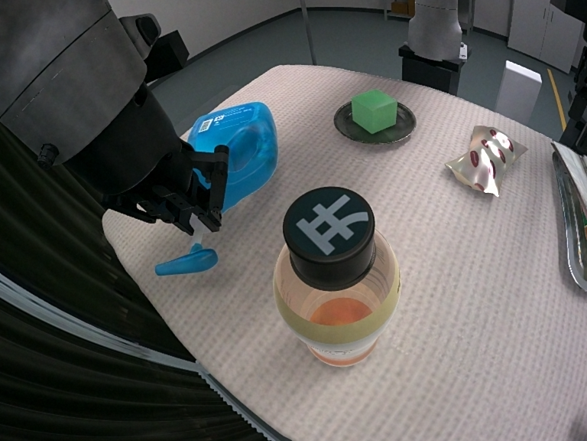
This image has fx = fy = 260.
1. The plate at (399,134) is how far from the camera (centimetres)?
I'd estimate 39.2 cm.
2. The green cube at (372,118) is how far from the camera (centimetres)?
I'd estimate 37.3 cm.
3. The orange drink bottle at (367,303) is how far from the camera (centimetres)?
I'd estimate 9.1 cm.
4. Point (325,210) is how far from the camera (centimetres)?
I'd estimate 8.3 cm.
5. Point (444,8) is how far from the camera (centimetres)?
I'd estimate 40.0 cm.
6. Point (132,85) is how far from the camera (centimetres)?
I'd estimate 10.7 cm.
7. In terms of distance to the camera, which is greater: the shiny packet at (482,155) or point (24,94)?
The shiny packet at (482,155) is the farther one.
